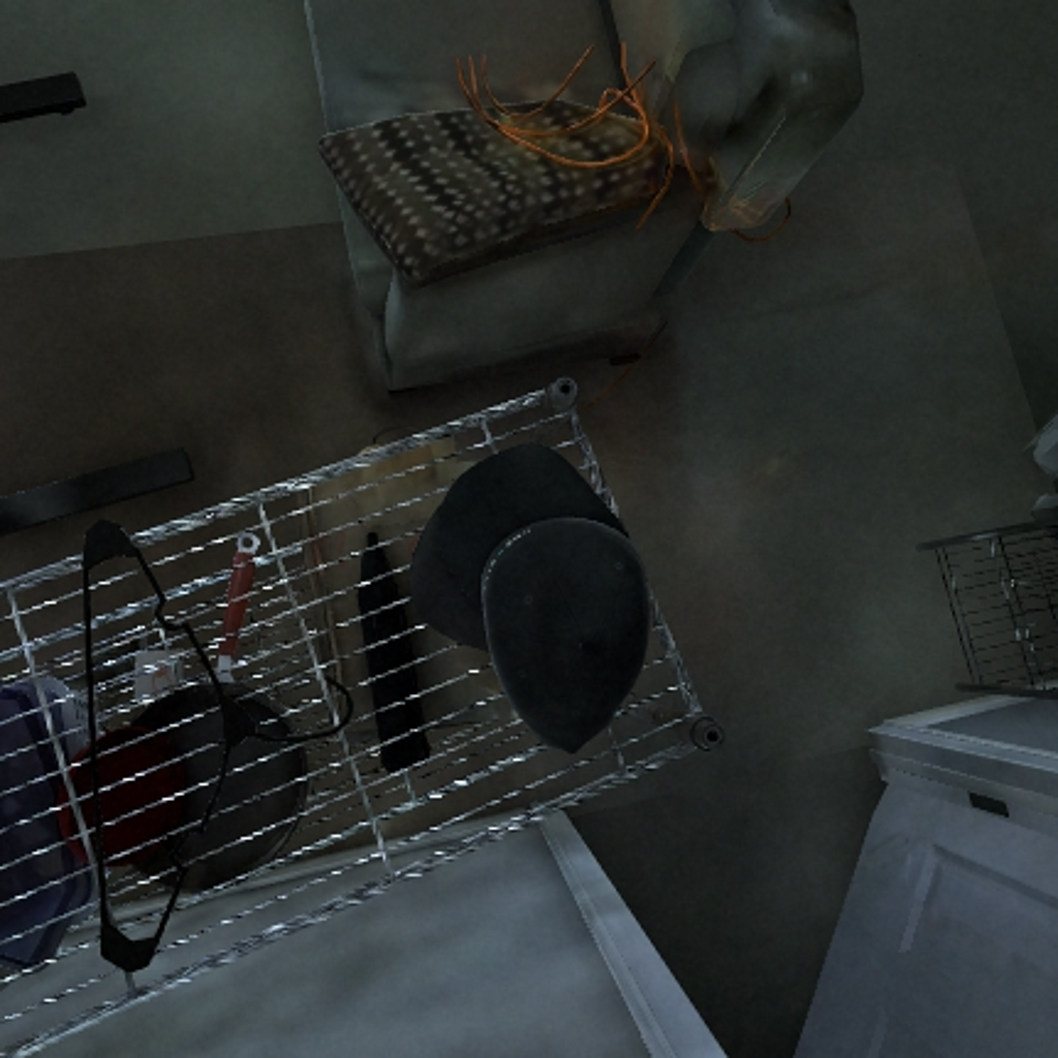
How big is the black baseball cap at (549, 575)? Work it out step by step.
Real size ≈ 25.6 cm
Endpoints: (496, 454), (613, 719)
Size in the image = √((613 - 496)² + (719 - 454)²) = 290 px
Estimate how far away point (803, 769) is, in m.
1.69
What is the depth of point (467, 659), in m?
0.94
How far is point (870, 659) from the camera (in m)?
1.76
